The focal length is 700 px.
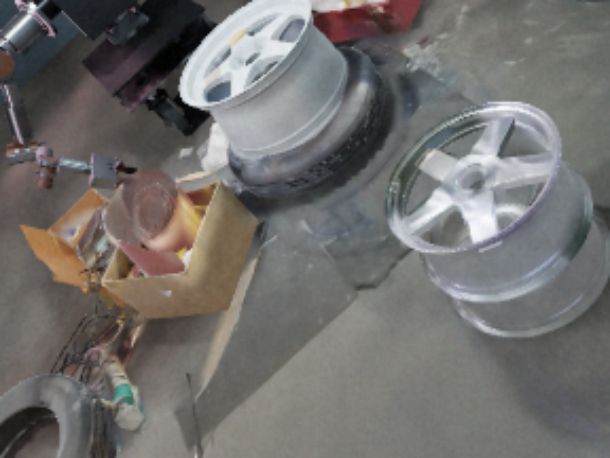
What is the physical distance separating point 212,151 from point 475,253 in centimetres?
139.6

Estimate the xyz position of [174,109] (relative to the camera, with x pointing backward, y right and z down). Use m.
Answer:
(-2.688, -0.508, -0.467)

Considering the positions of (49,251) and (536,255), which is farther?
(49,251)

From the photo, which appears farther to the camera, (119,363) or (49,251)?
(49,251)

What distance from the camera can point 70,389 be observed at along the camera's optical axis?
2.066m

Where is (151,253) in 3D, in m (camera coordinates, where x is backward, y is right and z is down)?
(-1.962, -0.431, 0.064)

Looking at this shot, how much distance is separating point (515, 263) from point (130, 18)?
199.7cm

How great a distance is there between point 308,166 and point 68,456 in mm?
1023

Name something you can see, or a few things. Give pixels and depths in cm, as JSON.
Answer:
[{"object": "chrome wheel", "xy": [522, 149], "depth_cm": 152.6}]

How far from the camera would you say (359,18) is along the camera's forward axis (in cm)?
243.1

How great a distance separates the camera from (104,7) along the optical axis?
2463 mm

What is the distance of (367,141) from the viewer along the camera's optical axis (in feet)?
6.908

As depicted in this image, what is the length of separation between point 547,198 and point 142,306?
134.1 centimetres

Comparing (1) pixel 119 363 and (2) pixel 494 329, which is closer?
(2) pixel 494 329

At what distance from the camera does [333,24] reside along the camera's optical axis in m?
2.526

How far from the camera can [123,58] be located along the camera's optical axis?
2.672 metres

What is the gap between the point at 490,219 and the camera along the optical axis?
1.313 meters

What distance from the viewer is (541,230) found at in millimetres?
1317
